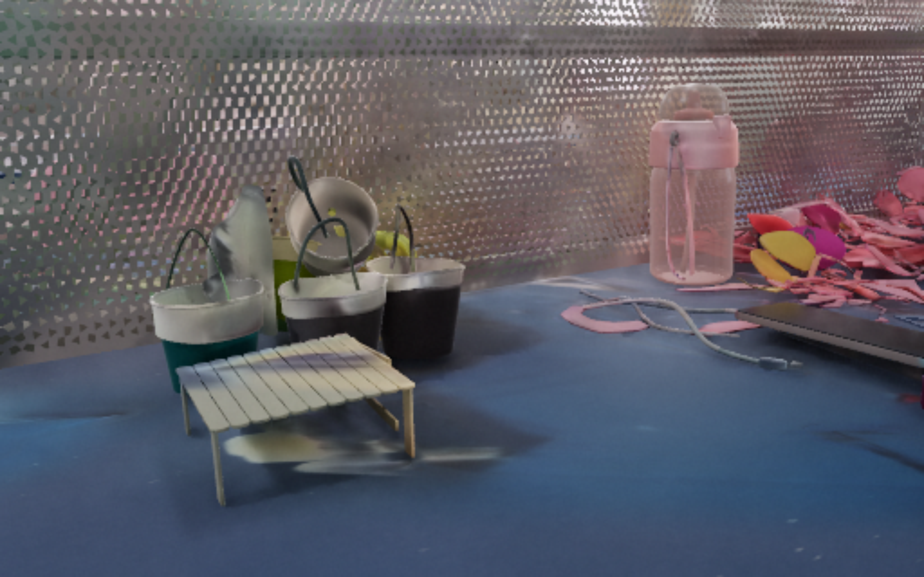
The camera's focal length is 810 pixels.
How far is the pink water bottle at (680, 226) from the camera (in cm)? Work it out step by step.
Physical size ≈ 8.3 cm
Opposite edges: (649, 226), (734, 226)
Size in pixels = 734 − 649 = 85 px
Depth = focal length × physical size / size in pixels = 810 × 8.3 / 85 = 79.1 cm
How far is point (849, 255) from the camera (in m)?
0.910
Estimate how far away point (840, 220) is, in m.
1.005
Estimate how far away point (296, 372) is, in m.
0.469
